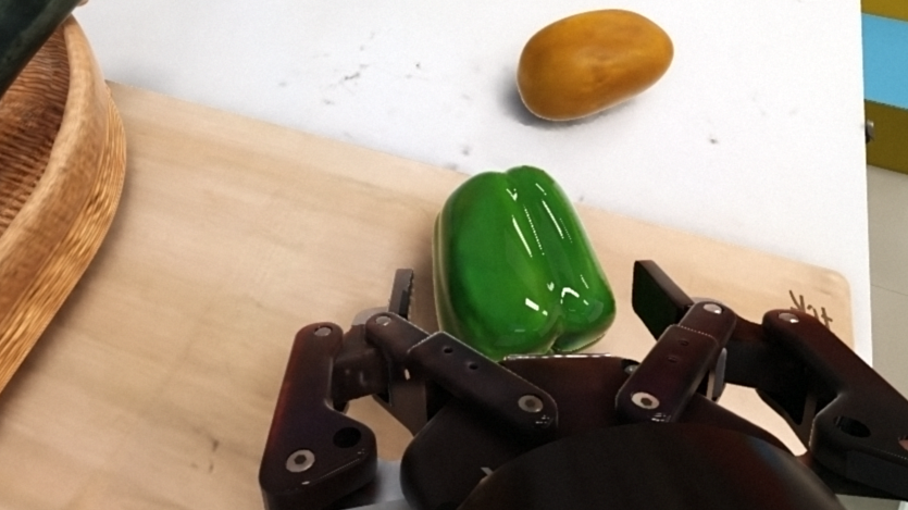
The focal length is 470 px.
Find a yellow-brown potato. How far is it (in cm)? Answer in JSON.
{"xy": [571, 74], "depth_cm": 27.4}
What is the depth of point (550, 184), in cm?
20.0
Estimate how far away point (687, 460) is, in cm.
6.5
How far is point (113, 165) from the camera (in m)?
0.241
